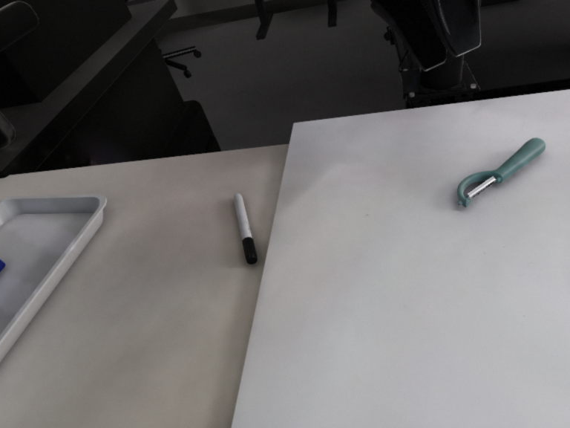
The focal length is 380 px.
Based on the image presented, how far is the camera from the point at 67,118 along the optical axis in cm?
102.4

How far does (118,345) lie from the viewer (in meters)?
0.476

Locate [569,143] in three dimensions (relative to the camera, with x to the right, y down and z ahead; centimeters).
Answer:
(40.4, -10.0, 51.5)

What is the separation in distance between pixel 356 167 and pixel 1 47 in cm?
88.5

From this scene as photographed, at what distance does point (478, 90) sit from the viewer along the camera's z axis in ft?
2.091

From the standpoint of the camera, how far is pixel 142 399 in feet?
1.377

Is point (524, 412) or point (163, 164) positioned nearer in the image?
point (524, 412)

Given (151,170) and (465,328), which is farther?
(151,170)

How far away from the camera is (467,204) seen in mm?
470

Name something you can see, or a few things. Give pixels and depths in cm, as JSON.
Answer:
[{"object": "teal peeler", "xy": [494, 177], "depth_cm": 48.7}, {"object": "white tray", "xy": [18, 225], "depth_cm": 70.4}, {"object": "marker pen", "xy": [252, 254], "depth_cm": 50.6}]

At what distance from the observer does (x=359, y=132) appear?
650 mm

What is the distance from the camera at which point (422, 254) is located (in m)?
0.445

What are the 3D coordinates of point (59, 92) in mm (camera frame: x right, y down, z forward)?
(-618, -334, 1112)

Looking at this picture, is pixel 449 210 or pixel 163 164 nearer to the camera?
pixel 449 210

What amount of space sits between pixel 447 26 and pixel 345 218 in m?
0.295

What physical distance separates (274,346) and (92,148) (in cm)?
104.4

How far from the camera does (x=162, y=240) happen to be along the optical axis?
0.592m

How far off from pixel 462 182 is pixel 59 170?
0.765 meters
